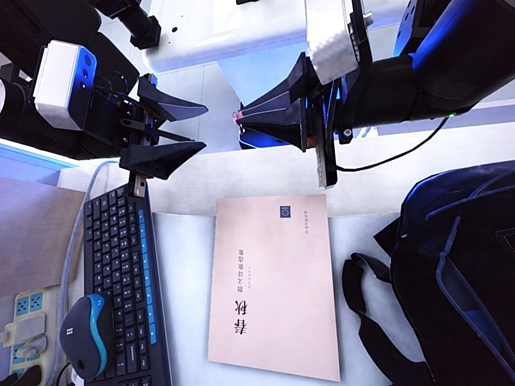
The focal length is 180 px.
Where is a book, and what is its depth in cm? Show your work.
Pixel: (250, 289)
Endpoints: (211, 292), (333, 287)
Size in pixels = √((333 − 211)² + (292 − 287)²) = 122 px
Physical size ≈ 16.4 cm
Distance from the camera = focal length × physical size / size in pixels = 180 × 16.4 / 122 = 24.2 cm
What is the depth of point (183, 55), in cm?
49.2
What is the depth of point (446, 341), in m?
0.14
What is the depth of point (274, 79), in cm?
71.8
